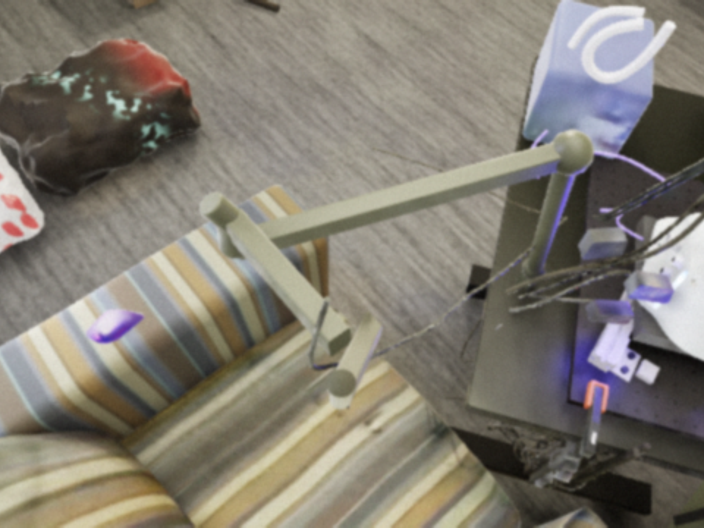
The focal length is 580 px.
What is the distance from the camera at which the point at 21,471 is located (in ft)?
2.456

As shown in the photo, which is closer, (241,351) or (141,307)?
(141,307)

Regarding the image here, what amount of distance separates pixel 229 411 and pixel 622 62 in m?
0.866

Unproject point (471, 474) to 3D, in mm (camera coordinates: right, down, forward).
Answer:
(208, 366, 988)

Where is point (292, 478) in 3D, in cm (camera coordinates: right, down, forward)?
(-9.7, 35.6, 96.3)

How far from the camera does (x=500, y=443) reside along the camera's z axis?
134.0 centimetres

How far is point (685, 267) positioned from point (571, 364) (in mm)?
191

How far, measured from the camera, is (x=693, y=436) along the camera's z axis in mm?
711

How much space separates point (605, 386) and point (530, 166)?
1.234ft

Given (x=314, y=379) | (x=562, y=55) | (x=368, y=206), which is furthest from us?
(x=314, y=379)

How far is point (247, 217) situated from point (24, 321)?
4.493 feet

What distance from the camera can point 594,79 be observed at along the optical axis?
0.844m

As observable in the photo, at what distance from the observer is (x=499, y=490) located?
0.987 metres

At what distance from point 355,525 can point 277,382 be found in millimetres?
281

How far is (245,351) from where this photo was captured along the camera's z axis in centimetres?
111.2

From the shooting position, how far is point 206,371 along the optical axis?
3.488ft

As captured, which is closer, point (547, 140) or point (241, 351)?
point (547, 140)

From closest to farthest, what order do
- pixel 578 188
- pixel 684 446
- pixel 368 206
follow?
1. pixel 368 206
2. pixel 684 446
3. pixel 578 188

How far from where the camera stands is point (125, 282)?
3.088ft

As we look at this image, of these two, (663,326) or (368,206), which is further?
(663,326)

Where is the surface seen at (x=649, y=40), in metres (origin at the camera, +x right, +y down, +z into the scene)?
(0.480, -0.362, 0.897)

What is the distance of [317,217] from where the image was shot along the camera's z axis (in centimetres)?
49.5

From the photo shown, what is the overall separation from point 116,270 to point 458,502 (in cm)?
116.1
